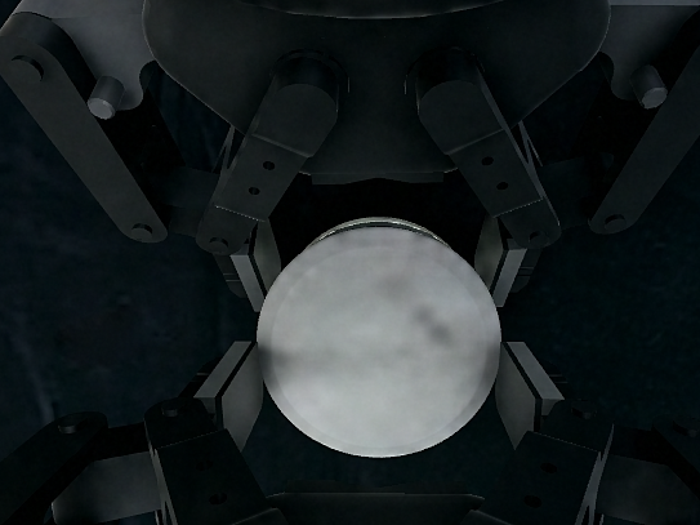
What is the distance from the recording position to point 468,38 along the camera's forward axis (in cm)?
8.4

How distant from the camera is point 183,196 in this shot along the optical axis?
13.2 cm

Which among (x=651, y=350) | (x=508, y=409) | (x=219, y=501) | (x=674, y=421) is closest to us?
(x=219, y=501)

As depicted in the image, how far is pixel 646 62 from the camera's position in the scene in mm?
94

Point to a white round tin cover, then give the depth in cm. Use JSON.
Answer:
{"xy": [361, 386], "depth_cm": 14.7}

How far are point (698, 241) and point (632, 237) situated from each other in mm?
24

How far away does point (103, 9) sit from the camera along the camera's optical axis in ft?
0.298

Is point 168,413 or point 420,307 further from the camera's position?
point 420,307

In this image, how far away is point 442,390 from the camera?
0.480ft

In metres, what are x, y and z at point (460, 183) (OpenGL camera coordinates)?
(0.040, 0.028, -0.175)

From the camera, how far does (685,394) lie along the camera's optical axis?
188 millimetres

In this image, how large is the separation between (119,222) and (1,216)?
0.094m

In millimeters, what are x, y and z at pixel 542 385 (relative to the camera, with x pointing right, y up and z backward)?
(46, -29, -116)

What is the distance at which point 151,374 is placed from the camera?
0.657 feet

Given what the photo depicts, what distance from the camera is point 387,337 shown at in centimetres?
14.3

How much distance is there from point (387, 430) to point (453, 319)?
41 millimetres

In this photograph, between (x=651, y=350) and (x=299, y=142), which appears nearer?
(x=299, y=142)

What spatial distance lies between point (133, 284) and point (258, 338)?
0.072m
